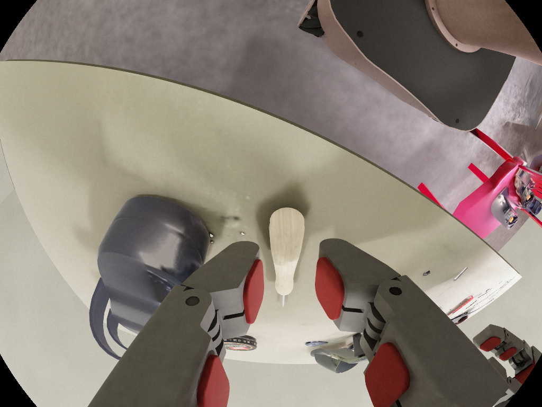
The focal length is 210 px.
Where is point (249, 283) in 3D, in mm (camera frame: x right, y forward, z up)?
(-10, 94, -37)

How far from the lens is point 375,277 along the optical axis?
0.087 metres

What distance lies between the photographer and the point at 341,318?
9.3 centimetres

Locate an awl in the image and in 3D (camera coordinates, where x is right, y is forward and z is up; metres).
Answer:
(286, 246), at (0.009, 0.132, -0.027)

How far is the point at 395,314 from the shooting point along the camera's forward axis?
6.2cm

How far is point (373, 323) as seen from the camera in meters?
0.076

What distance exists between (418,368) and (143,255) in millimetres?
132

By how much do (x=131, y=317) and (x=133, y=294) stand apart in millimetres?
90

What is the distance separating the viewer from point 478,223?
51.1 centimetres

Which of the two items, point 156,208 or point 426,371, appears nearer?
point 426,371

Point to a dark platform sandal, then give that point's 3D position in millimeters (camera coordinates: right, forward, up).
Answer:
(163, 231), at (-65, 117, -17)

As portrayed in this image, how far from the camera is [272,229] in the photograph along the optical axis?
13.0 cm

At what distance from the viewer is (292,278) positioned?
0.567ft

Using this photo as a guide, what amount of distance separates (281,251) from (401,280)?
7.7cm

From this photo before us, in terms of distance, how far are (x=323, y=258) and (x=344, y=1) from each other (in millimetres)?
385

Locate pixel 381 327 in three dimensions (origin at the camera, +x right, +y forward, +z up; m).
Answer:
(0.048, 0.073, -0.053)

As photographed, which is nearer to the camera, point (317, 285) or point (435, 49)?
point (317, 285)

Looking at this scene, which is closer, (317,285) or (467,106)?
(317,285)

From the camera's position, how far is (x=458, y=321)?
47.4cm
